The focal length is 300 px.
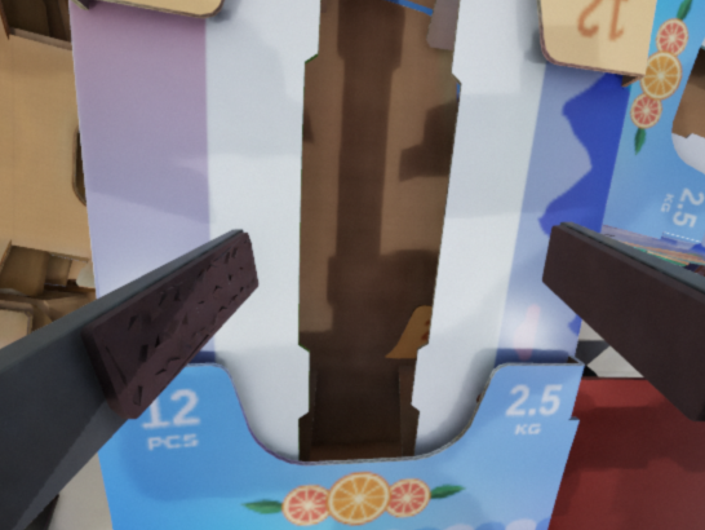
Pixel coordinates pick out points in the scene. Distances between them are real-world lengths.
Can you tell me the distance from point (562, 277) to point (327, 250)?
6.85 inches

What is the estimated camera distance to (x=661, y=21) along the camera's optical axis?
8.21 inches

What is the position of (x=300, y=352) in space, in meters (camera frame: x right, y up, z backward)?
(-0.025, -0.045, -0.157)

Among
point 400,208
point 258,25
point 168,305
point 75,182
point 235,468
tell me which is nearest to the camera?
point 168,305

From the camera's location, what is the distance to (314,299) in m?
0.242

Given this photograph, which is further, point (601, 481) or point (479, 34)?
point (601, 481)

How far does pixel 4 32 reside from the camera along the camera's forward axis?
38.7 centimetres

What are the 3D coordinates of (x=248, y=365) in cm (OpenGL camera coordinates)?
(-5.0, -5.1, -15.7)

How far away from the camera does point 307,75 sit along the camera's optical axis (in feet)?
0.695

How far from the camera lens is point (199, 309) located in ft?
0.245

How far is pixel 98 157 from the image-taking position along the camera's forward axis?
138mm

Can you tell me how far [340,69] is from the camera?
8.31 inches

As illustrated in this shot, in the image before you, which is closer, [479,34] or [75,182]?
[479,34]

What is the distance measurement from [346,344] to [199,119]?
0.183m

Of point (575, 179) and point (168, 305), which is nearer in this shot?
point (168, 305)

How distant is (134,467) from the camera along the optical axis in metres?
0.157

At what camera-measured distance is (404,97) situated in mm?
215

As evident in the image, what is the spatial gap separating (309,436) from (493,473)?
12.4 centimetres

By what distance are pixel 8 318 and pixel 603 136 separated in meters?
0.693

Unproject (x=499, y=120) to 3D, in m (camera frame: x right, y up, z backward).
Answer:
(0.073, 0.070, -0.137)

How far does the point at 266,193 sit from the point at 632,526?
0.757 m

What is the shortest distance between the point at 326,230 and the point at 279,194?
0.091 meters

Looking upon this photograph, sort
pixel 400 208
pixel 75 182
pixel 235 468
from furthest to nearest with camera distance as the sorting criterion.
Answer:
pixel 75 182
pixel 400 208
pixel 235 468
